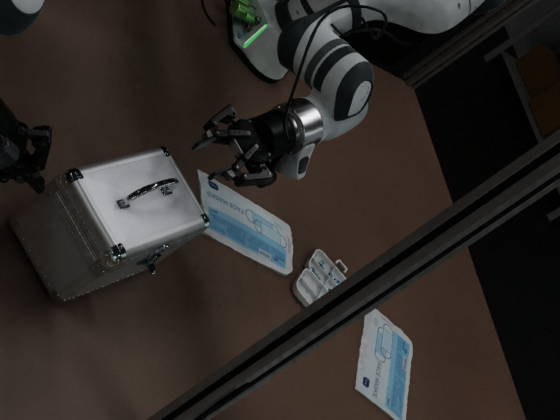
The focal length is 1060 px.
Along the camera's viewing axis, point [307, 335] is 139cm out.
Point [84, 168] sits 157cm from the camera.
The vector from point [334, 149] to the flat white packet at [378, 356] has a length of 55cm.
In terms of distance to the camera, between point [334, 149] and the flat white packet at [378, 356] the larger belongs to point [334, 149].
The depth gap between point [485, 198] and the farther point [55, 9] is 74cm.
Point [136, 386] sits 165cm from the camera.
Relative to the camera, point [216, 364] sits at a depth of 181cm.
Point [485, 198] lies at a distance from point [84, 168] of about 63cm.
